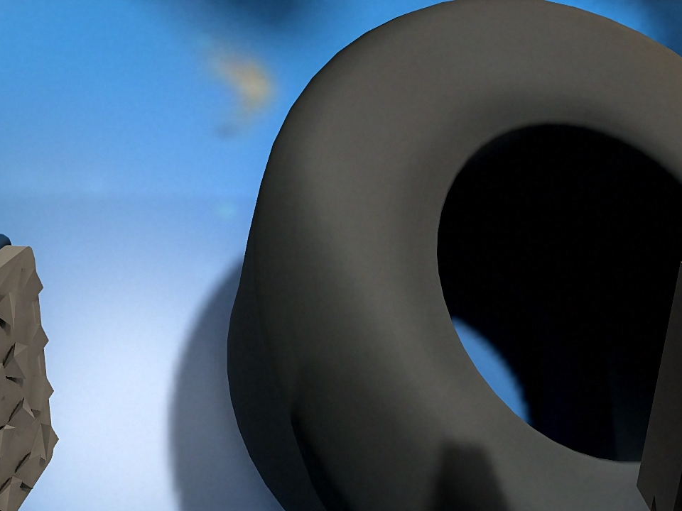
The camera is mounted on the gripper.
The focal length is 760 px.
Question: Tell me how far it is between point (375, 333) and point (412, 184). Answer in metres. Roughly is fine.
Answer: ~0.03 metres.

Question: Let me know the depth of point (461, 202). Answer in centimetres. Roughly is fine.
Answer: ~17 centimetres.

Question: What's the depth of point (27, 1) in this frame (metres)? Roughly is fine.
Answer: ~0.20 metres.

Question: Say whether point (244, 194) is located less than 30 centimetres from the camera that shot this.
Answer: Yes.

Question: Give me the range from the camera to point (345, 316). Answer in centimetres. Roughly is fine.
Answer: ~11 centimetres.

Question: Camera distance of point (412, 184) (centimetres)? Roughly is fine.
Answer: ~12 centimetres.

